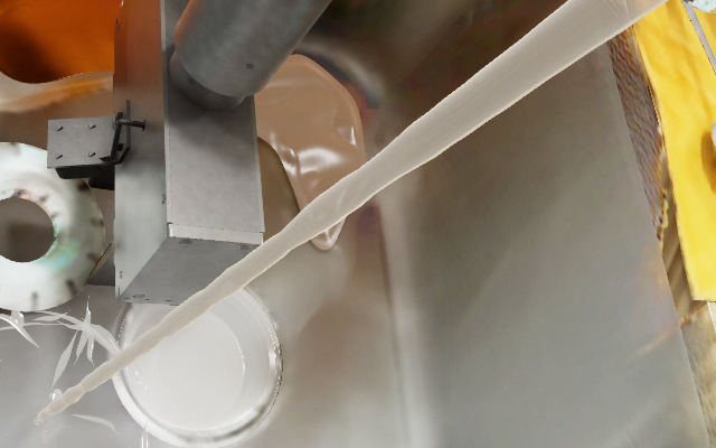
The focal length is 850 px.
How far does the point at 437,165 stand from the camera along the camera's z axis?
2.097 ft

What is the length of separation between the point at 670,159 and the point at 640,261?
58 mm

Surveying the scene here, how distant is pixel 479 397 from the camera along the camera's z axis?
22.35 inches

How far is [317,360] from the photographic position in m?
0.581

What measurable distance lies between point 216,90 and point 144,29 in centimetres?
7.8

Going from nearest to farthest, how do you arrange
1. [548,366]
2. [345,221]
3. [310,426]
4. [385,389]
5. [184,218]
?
[184,218] → [548,366] → [310,426] → [385,389] → [345,221]

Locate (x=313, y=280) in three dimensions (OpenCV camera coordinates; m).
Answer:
(-0.031, 0.040, 0.604)

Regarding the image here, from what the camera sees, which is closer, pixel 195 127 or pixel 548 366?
pixel 195 127

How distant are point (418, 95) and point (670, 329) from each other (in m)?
0.298

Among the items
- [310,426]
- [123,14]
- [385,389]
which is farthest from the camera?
[385,389]

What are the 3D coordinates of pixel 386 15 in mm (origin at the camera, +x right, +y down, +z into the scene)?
(23, -165, 671)

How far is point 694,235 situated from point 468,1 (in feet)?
0.865

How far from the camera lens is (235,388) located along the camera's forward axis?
565 millimetres

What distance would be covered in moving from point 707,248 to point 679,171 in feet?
0.144

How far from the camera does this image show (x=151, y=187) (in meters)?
0.375

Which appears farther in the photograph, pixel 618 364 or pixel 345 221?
pixel 345 221

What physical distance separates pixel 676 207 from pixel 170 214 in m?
0.263

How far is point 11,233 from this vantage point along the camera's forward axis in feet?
1.655

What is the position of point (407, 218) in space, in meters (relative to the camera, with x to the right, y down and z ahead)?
(0.038, -0.004, 0.654)

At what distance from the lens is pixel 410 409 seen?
60.0cm

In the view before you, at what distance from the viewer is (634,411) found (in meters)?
0.460

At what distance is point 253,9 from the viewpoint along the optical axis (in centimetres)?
31.7
